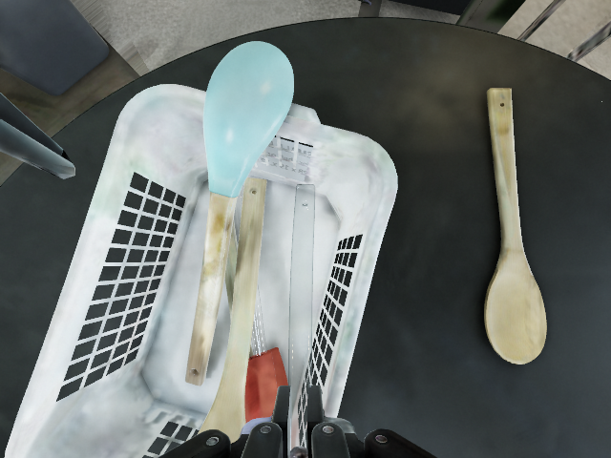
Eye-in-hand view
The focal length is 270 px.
How far into the scene is the wooden utensil located at (x=251, y=218), counting from the camera? Roughly is fine.
Answer: Approximately 26 cm
Can you tell me which is farther away, the wooden spoon located at (x=516, y=322) or the white basket located at (x=119, y=412)?
Answer: The wooden spoon
Need depth of the blue spoon located at (x=250, y=111) from the camera. Roughly is fine.
Answer: Approximately 17 cm
Along the viewing direction, how far away is the spot at (x=249, y=180)? Roughly is fine.
Answer: Approximately 28 cm
